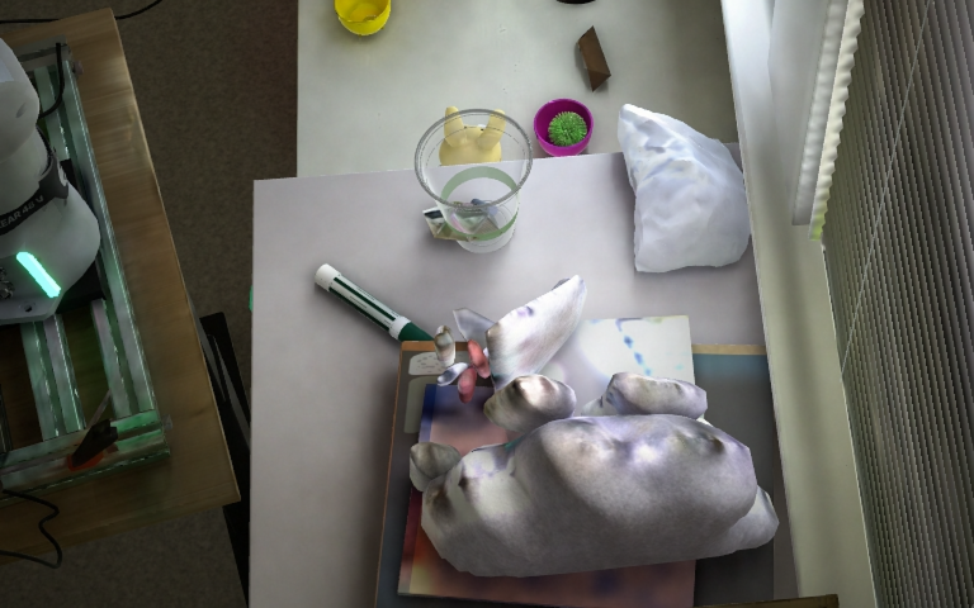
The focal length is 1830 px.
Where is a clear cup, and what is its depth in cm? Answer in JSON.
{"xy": [491, 158], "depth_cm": 150.6}
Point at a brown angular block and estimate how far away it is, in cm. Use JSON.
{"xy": [596, 63], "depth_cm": 183.8}
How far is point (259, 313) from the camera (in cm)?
151.5
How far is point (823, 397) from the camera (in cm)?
136.4
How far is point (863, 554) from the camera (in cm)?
130.5
